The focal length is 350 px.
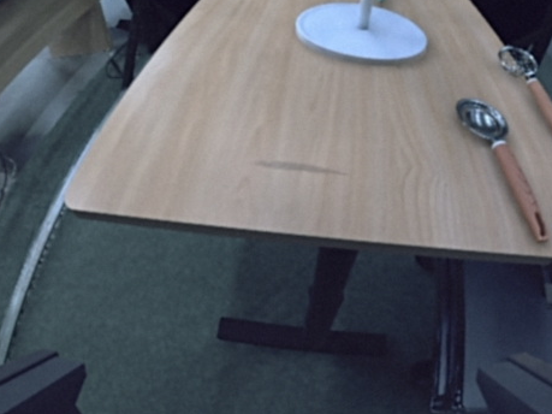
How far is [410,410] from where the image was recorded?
2.409 ft

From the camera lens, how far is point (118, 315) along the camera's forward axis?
2.989ft

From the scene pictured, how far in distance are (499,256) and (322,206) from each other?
0.174 m

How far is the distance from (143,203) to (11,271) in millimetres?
1108

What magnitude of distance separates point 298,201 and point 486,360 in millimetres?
405

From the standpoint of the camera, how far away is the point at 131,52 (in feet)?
4.844

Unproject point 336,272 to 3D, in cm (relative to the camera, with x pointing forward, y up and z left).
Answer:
(43.4, -8.4, -7.7)

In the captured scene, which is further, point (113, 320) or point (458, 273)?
point (113, 320)

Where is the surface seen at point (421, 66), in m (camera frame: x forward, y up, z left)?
(0.438, 0.202, -0.205)

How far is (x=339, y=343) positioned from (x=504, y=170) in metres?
0.650

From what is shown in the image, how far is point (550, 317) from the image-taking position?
453 mm

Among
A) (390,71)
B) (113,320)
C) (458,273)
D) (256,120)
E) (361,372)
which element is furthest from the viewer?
(113,320)

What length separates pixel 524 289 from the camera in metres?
0.489

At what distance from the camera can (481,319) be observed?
46.8 cm

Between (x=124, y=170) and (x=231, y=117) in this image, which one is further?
(x=231, y=117)

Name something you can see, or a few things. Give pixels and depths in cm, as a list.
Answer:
- brown-handled kitchen utensil [535, 214]: 27.4 cm
- mesh strainer [544, 101]: 37.1 cm

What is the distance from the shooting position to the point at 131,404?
2.503ft

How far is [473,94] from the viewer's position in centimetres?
40.4
